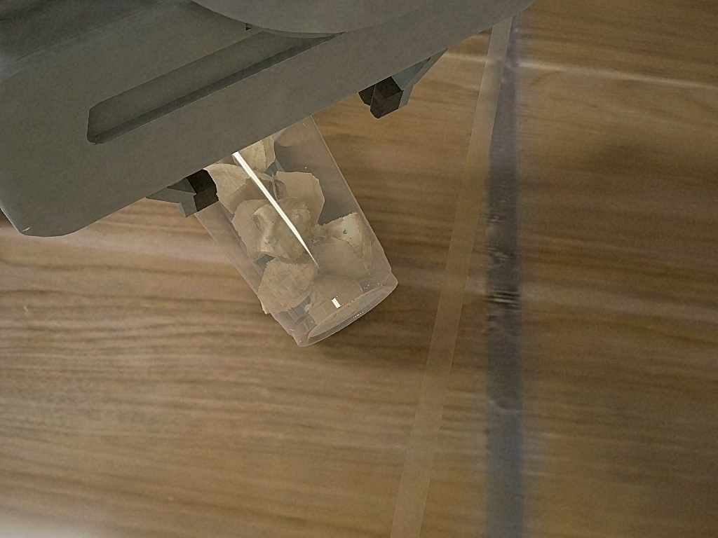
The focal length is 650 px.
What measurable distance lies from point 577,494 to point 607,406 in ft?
0.17

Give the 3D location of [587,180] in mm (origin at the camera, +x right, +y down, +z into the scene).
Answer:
(145, -56, 411)

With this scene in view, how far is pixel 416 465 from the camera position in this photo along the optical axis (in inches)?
13.01

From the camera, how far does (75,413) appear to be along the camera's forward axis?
0.33 m

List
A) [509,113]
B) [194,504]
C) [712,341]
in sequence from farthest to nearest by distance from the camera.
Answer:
[509,113], [712,341], [194,504]

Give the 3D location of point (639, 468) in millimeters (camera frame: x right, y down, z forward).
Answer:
(146, 104, 337)

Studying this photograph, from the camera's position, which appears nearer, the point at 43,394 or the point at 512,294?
the point at 43,394

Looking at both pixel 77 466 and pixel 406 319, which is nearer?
pixel 77 466

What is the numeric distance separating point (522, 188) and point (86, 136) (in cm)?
29.9

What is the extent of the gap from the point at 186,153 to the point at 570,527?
26.2 cm

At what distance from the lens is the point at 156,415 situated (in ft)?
1.09

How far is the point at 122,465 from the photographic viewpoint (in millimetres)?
321

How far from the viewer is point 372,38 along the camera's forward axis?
0.20m

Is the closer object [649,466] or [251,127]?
[251,127]

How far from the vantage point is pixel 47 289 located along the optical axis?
0.36m

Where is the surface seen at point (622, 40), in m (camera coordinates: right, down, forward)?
(0.189, -0.164, 0.463)

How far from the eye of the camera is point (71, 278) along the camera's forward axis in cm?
36.1

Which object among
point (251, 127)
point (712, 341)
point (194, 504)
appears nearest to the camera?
point (251, 127)

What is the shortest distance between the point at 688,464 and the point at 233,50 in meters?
0.31

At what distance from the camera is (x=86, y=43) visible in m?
0.14

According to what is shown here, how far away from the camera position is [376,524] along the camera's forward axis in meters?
0.32

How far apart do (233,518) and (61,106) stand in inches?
9.13

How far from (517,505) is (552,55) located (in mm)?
302
